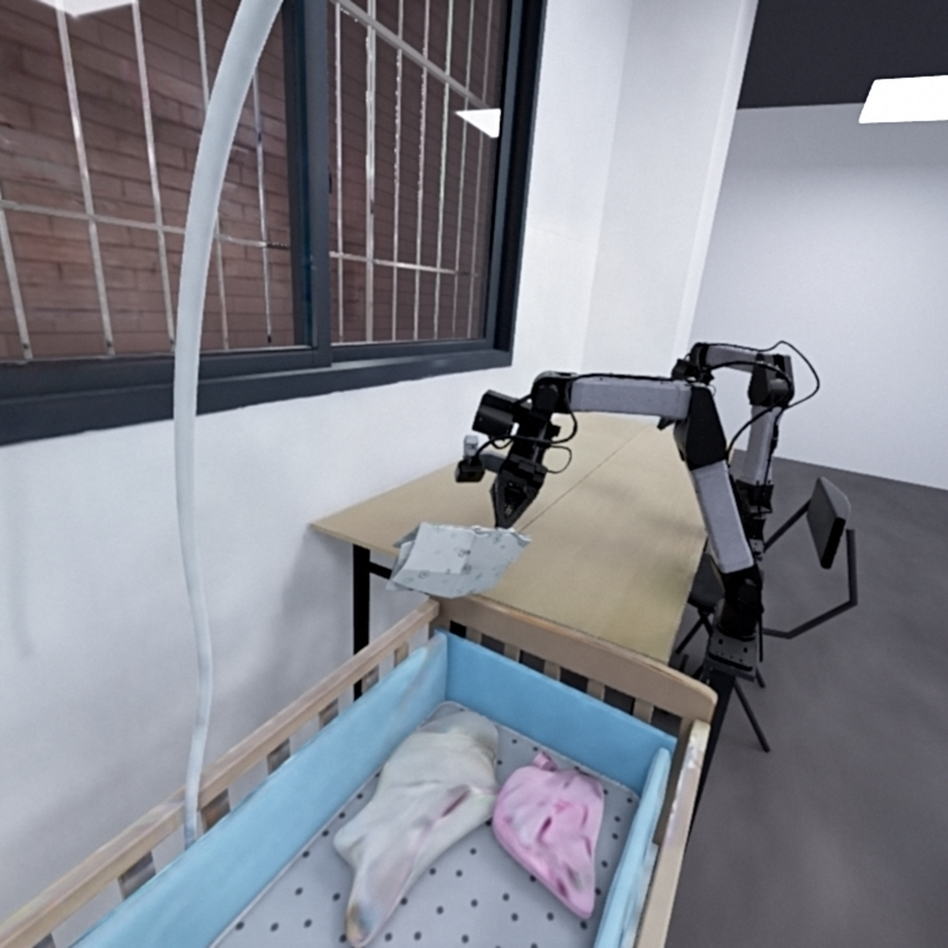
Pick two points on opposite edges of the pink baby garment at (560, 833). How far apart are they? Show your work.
True size ~ 17.0 cm
Edge pixels: (528, 870), (602, 788)
Apparent size = sqrt((602 - 528)**2 + (870 - 788)**2) = 110 px
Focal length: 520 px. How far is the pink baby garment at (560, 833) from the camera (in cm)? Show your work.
Distance = focal length * true size / apparent size = 520 * 17.0 / 110 = 80.4 cm
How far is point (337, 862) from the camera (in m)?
0.709
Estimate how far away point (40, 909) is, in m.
0.478
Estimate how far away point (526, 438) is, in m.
0.734
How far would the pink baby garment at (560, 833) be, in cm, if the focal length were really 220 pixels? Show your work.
Distance = focal length * true size / apparent size = 220 * 17.0 / 110 = 34.0 cm
